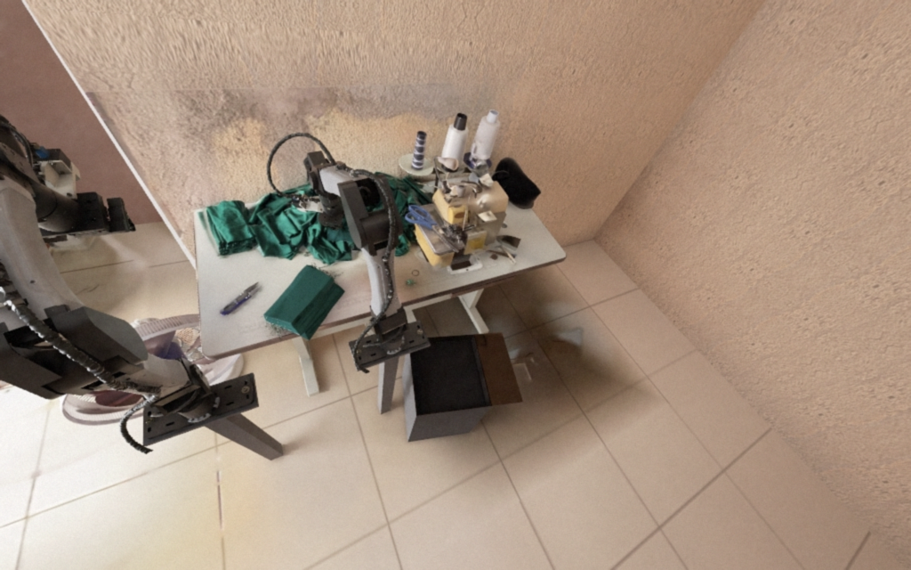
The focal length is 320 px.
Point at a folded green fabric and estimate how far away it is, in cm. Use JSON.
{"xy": [305, 294], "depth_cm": 88.3}
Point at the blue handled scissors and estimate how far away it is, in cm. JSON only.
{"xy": [428, 221], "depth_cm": 106.4}
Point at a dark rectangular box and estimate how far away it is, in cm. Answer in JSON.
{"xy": [498, 388], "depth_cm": 122.6}
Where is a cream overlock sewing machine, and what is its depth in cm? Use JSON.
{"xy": [479, 207], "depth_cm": 104.7}
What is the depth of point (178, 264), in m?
1.709
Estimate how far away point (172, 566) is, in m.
1.032
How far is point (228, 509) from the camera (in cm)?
114.3
